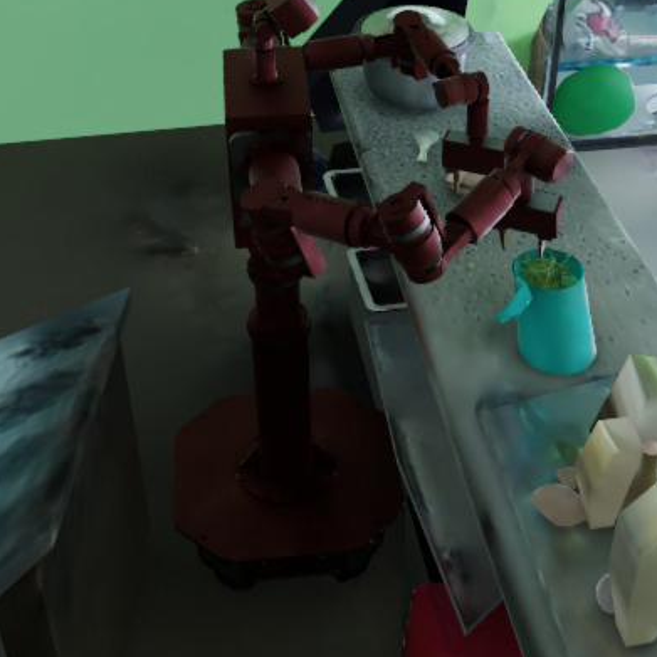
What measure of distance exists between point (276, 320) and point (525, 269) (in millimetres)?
621

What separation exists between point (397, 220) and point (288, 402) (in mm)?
1098

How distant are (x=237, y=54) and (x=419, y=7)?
2.358 feet

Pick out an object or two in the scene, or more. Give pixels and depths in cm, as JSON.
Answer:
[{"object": "tan upright box", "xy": [600, 461], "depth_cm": 177.4}, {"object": "pale angular block", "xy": [635, 572], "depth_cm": 156.7}, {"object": "turquoise container", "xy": [553, 315], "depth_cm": 217.9}]

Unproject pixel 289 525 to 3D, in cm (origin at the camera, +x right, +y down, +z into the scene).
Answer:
(-9.2, 46.9, 283.2)

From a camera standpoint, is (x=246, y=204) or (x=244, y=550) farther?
(x=244, y=550)

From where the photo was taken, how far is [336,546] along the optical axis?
277.8 centimetres

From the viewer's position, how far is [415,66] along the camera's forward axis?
8.656 ft

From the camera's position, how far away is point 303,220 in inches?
74.71

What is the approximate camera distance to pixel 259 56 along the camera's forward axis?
2.230 m

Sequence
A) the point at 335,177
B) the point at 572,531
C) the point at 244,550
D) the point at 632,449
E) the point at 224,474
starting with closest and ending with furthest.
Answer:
the point at 632,449, the point at 572,531, the point at 244,550, the point at 224,474, the point at 335,177

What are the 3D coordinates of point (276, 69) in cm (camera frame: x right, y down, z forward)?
(-10.4, -51.5, 231.5)

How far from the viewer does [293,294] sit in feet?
8.464

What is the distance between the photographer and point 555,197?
2026mm

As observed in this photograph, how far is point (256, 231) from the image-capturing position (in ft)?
6.586

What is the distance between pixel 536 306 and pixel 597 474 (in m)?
0.485

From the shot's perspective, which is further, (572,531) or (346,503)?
(346,503)

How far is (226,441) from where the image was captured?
305.3 centimetres
